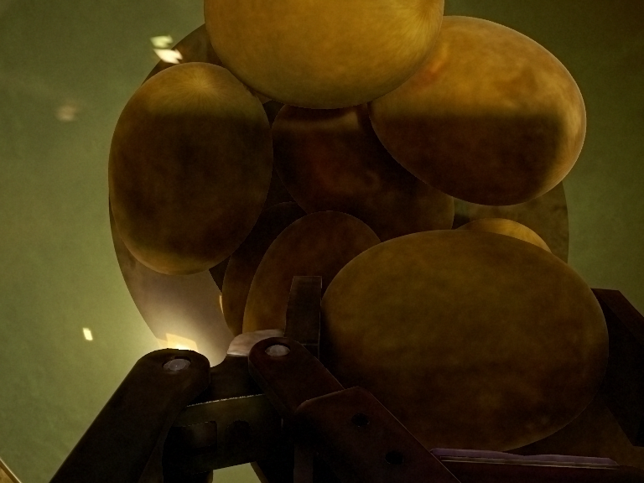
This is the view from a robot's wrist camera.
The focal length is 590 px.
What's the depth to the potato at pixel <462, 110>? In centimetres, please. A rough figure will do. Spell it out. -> sixteen centimetres
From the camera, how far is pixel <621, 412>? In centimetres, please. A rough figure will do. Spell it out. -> thirteen centimetres
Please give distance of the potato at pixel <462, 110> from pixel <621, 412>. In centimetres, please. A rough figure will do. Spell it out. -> nine centimetres
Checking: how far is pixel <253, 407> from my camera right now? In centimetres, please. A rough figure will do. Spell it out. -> eleven centimetres
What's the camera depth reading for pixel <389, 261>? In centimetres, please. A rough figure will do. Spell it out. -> thirteen centimetres
